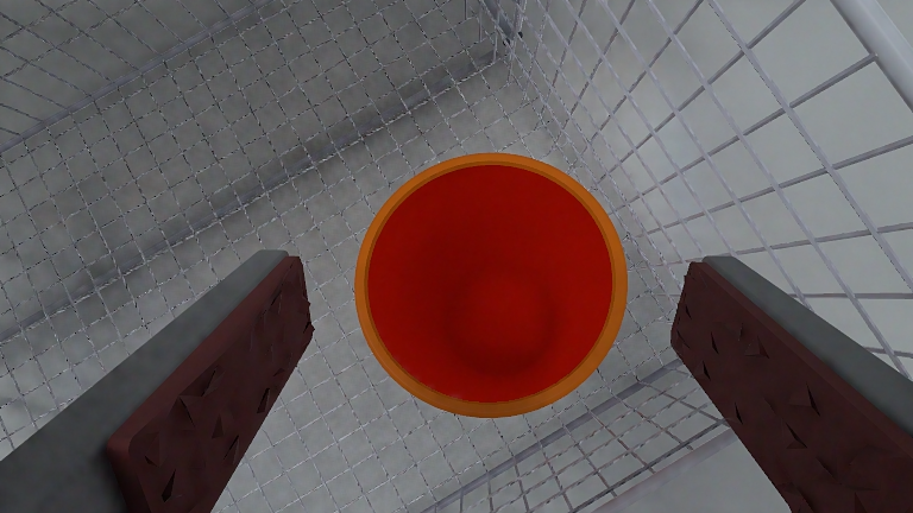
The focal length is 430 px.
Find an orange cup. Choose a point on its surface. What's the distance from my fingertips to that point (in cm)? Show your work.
Where the fingertips would meet: at (490, 299), depth: about 7.4 cm
Orange cup: at (488, 233), depth: about 16.4 cm
Forward = object depth - fingertip depth = 16.4 - 7.4 = 9.0 cm
Right of the fingertips: about 0.6 cm
Down from the fingertips: about -1.7 cm
Distance = sqrt(forward^2 + right^2 + down^2) = sqrt(9.0^2 + 0.6^2 + (-1.7)^2) = 9.2 cm
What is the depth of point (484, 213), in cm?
14.9
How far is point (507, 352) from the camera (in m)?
0.182
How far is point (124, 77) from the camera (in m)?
0.210
